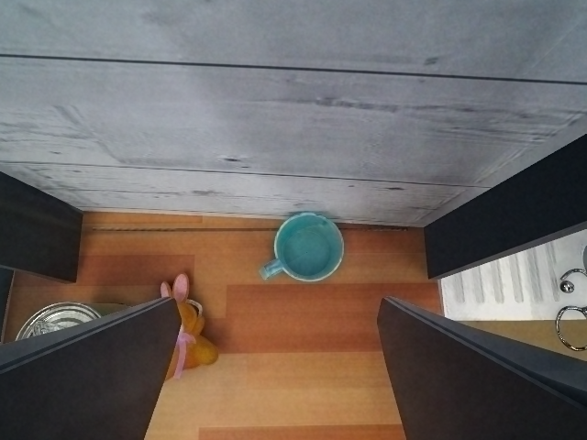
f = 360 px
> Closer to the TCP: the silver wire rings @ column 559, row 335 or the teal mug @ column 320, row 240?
the teal mug
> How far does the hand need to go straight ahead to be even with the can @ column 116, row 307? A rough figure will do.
5 inches
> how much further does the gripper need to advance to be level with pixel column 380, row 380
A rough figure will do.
4 inches
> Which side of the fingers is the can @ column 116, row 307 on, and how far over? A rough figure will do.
left by 6 inches
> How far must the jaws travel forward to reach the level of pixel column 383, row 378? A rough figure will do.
4 inches
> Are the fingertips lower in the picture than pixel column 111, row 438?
no
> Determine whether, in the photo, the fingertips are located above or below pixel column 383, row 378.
above
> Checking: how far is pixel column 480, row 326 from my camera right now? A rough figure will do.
17 inches
